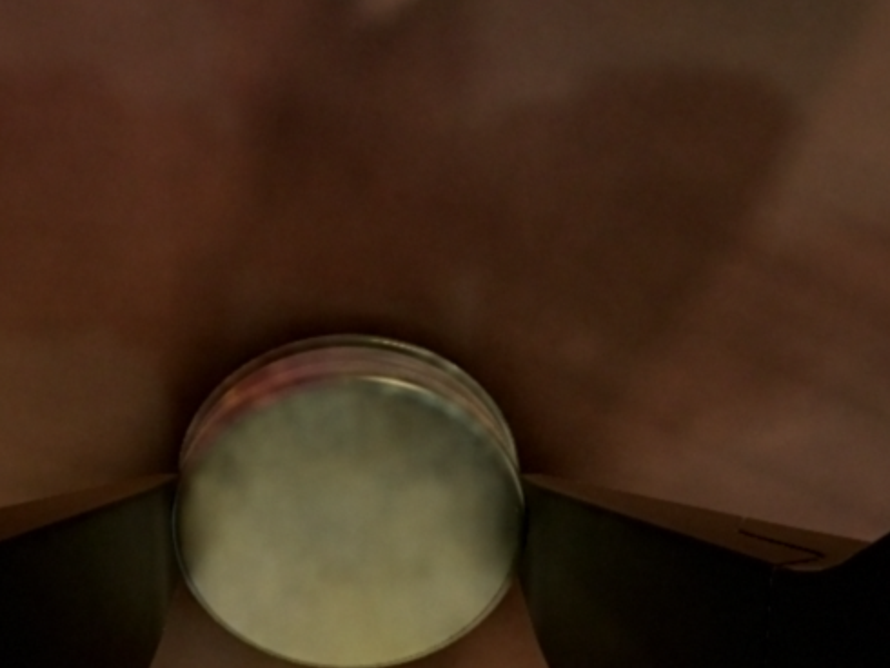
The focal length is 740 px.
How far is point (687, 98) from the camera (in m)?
0.083
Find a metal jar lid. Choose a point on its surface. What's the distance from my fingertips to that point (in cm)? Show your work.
Where the fingertips would meet: at (332, 518), depth ≈ 9.9 cm
Metal jar lid: at (382, 451), depth ≈ 8.4 cm
Forward = object depth − fingertip depth = 8.4 − 9.9 = -1.5 cm
Right of the fingertips ≈ 0.6 cm
Down from the fingertips ≈ -1.1 cm
Straight-line distance = √(forward² + right² + down²) = √((-1.5)² + 0.6² + (-1.1)²) = 2.0 cm
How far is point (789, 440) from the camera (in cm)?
9.9
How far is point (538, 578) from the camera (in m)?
0.084
